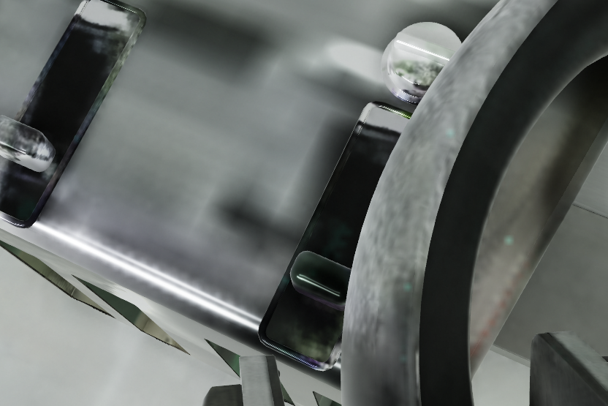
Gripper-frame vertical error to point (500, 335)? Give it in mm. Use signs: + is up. -128
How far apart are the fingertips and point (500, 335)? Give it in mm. 363
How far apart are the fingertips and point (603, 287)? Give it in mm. 386
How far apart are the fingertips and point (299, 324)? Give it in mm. 136
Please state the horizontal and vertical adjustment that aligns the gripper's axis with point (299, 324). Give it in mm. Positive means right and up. (-4, -42)
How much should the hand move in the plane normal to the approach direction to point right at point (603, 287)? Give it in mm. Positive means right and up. (194, -101)
